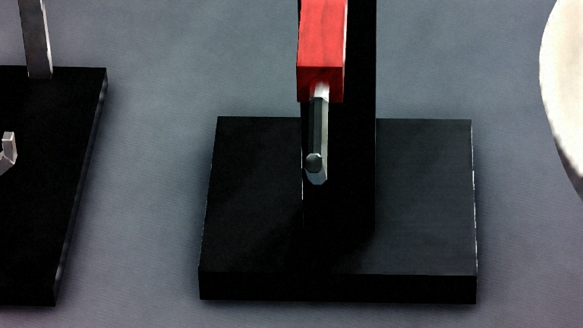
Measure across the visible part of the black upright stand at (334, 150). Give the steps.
Physical size ≈ 8.4 cm
Opposite edges: (213, 148), (472, 153)
Size in the image = √((472 − 213)² + (153 − 148)²) = 259 px
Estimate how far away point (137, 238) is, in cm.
60.0
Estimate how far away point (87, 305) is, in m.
0.58
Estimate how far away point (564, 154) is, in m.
0.46
